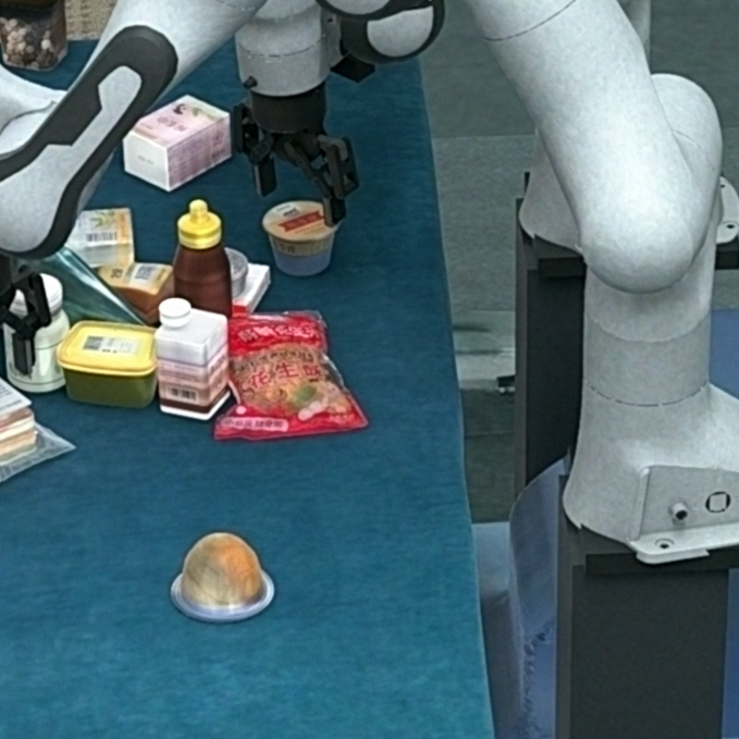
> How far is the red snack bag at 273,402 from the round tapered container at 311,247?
0.8 feet
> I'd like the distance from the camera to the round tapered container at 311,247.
12.1 feet
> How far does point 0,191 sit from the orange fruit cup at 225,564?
1.2 feet
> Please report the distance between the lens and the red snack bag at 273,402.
11.4 feet
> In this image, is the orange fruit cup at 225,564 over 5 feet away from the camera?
yes
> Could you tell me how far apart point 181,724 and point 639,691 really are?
1.6 feet
